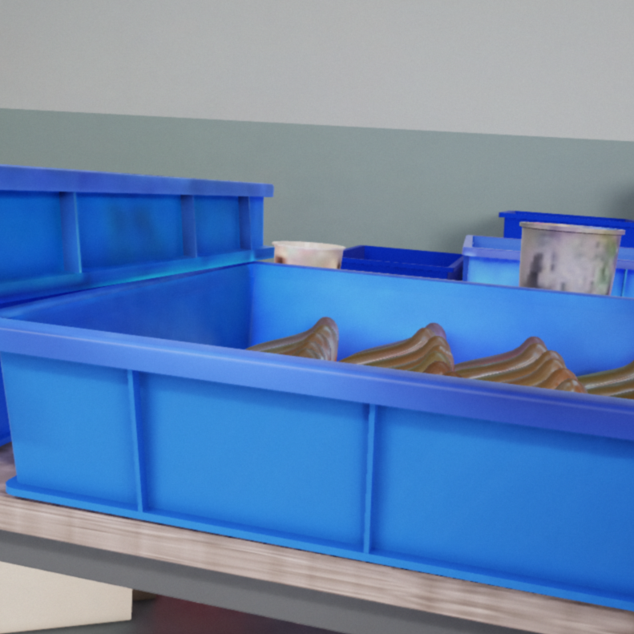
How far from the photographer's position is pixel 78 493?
41.7 cm

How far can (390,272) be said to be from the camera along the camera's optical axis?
2348mm

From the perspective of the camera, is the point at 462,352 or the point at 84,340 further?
the point at 462,352

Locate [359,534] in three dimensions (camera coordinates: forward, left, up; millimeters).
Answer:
(378, -20, -103)

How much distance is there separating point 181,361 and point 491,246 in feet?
4.322

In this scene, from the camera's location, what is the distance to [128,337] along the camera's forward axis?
377 mm

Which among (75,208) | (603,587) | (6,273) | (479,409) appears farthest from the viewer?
(75,208)

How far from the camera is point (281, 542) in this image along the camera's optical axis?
0.383m

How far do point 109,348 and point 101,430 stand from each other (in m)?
0.054

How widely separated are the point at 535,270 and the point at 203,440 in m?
0.551

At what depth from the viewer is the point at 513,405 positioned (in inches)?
12.67

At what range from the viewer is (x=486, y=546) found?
36.1 centimetres

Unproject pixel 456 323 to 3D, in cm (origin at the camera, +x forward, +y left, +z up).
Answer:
(71.6, -12.6, -0.6)

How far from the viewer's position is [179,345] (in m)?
0.367

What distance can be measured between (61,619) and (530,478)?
143.9 centimetres

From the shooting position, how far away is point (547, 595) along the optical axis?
0.353m

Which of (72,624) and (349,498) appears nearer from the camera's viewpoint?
(349,498)
